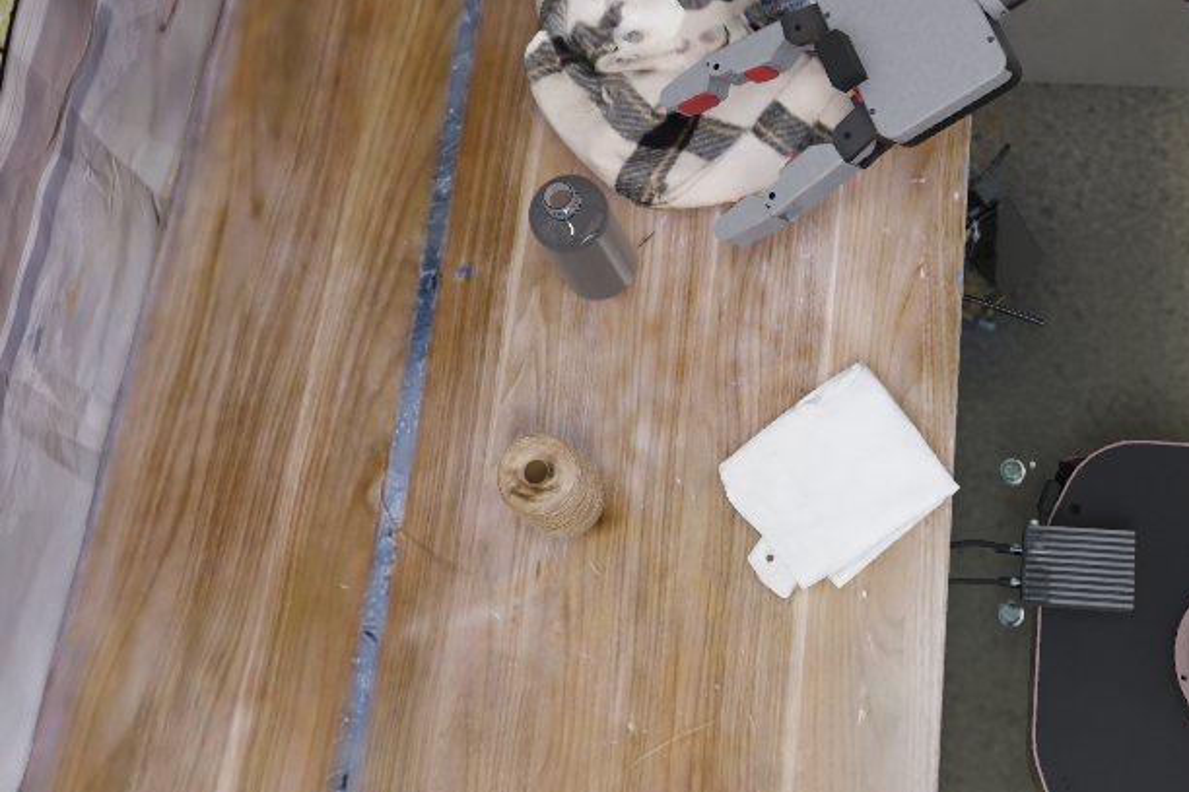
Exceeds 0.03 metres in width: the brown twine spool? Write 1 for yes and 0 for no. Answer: 1
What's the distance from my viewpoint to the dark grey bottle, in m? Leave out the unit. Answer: 1.31
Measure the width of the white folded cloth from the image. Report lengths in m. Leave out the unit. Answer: 0.16
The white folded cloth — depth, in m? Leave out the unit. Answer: 1.29
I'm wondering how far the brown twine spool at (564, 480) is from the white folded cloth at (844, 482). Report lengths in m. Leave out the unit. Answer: 0.23
